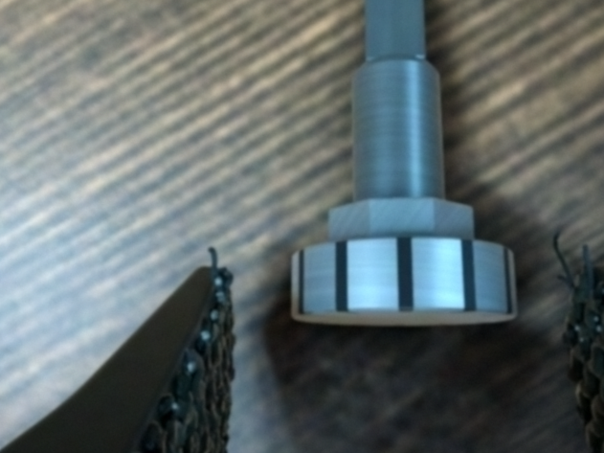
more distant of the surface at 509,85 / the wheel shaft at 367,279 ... the surface at 509,85
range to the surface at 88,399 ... 5.5 cm
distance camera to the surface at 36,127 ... 10.8 cm
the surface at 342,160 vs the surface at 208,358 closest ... the surface at 208,358
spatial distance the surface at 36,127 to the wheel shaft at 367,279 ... 6.4 cm
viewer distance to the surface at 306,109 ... 10.3 cm
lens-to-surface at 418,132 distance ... 8.5 cm
